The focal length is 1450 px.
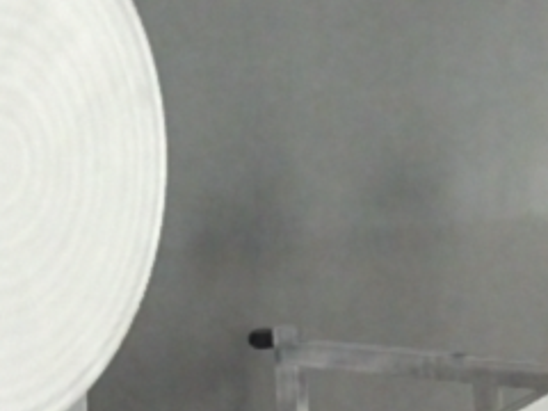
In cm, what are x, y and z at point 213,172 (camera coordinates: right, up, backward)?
(-8.5, 4.7, -204.3)

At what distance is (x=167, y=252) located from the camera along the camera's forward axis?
1.958 metres

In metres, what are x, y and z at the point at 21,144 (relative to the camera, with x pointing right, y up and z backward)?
(-0.018, 0.004, -0.101)

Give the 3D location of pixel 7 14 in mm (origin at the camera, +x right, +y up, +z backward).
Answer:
(-18, 13, -99)

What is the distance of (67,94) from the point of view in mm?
105

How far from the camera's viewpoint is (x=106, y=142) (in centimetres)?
10.8

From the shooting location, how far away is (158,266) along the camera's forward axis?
1941 millimetres

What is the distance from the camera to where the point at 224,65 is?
2060mm

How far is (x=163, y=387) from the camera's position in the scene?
195.6 centimetres

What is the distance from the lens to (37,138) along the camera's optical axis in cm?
10.2

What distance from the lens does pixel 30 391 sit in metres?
0.102

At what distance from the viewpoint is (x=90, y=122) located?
0.351ft

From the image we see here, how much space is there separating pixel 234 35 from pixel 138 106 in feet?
6.500
